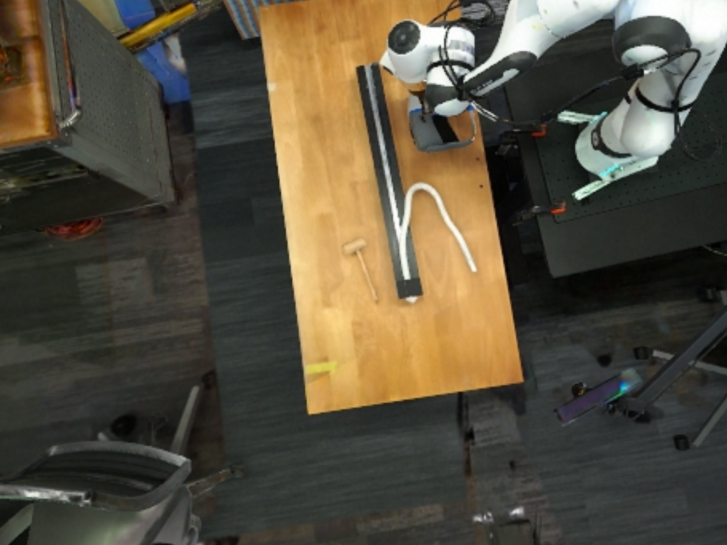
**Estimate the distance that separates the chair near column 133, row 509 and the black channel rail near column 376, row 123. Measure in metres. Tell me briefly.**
About 1.19 m apart.

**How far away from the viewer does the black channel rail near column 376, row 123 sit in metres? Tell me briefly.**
It's about 1.50 m away.

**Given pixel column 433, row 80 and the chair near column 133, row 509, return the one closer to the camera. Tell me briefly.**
Pixel column 433, row 80 is nearer.

